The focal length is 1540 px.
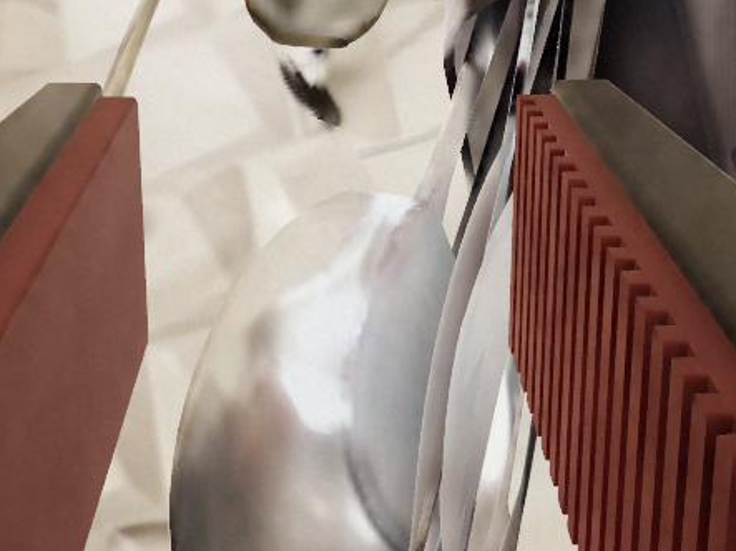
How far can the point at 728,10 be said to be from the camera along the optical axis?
12.39 inches

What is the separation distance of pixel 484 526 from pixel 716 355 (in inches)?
6.38

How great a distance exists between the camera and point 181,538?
0.189 m

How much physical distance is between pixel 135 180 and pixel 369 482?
0.114 meters

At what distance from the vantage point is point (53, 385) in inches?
3.30

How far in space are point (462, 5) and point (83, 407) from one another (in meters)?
0.185

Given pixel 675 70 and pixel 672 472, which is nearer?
pixel 672 472

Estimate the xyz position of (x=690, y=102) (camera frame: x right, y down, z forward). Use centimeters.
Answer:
(7.9, -4.2, 37.9)

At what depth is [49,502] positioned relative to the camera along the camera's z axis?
82mm

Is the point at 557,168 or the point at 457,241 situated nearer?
the point at 557,168

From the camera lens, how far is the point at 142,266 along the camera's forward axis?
12.4 cm

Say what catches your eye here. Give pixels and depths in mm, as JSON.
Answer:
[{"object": "cutlery", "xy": [480, 462], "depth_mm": 197}]

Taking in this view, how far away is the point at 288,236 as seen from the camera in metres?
0.223

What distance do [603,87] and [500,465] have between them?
0.407ft

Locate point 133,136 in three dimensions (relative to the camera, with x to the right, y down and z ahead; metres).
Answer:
(-0.018, -0.011, 0.119)

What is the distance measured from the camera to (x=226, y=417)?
20.9 centimetres

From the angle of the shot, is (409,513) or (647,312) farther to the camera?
(409,513)

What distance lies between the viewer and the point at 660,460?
71 mm
